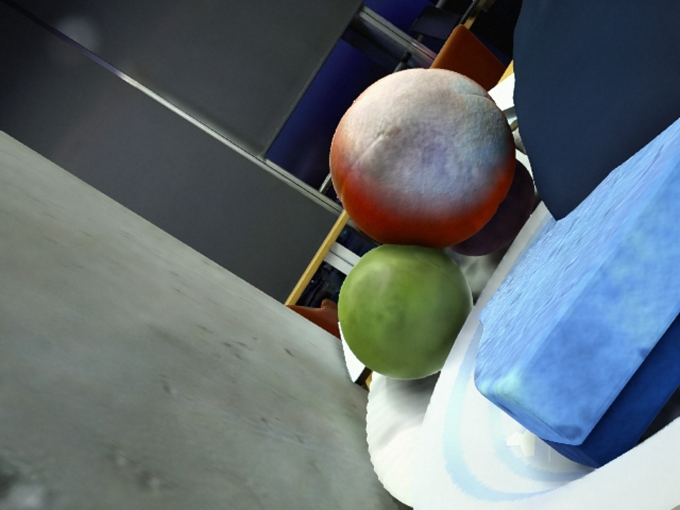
1. What's the distance from my viewpoint to the green round fruit @ [407, 290]?
(a) 18 cm
(b) 27 cm
(a) 18 cm
2. Give me the depth of the spot at pixel [354, 287].
(a) 19 cm
(b) 29 cm
(c) 42 cm
(d) 61 cm
(a) 19 cm
3. Which of the spot at pixel [570, 472] and the spot at pixel [434, 248] is at the greater distance from the camera?
(a) the spot at pixel [434, 248]
(b) the spot at pixel [570, 472]
(a) the spot at pixel [434, 248]
4. Is the distance from the camera to the spot at pixel [577, 78] greater than the distance to the spot at pixel [578, 375]?
(a) No
(b) Yes
(b) Yes
5. Find the depth of the spot at pixel [391, 235].
(a) 19 cm
(b) 13 cm
(a) 19 cm
6. How far back from the lens is the spot at pixel [155, 312]?
(a) 136 cm
(b) 38 cm
(c) 20 cm
(d) 72 cm
(c) 20 cm
